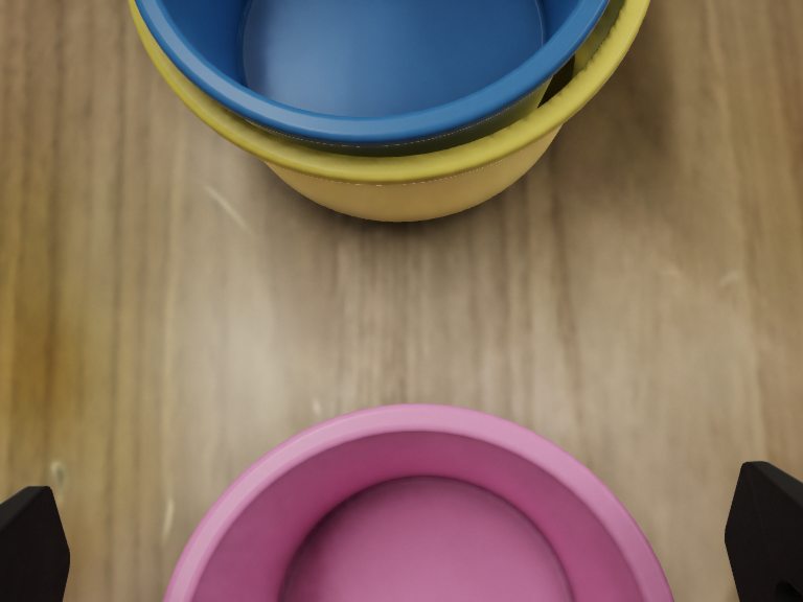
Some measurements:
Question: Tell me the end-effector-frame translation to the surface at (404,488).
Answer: right: 2mm, down: 33mm, forward: 39mm

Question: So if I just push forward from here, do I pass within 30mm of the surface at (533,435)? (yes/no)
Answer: yes

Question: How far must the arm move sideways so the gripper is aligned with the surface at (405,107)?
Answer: right: 3mm

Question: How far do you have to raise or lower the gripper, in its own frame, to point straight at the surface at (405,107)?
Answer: up: 24mm

